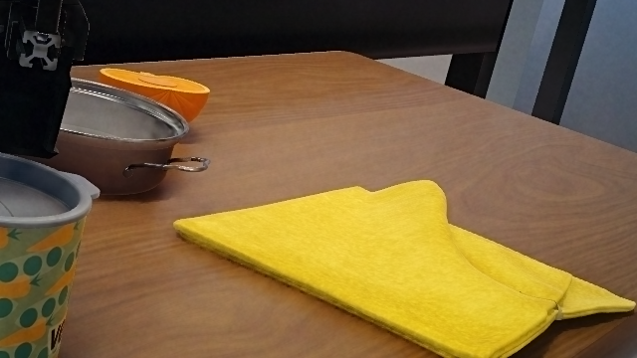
Looking through the camera, the yellow cloth near <410, 245> is about 586 millimetres away.
Pixel <484, 239> appears at a camera distance of 658 millimetres.
The depth gap between pixel <35, 331> and the farther pixel <484, 162> is 448 millimetres.
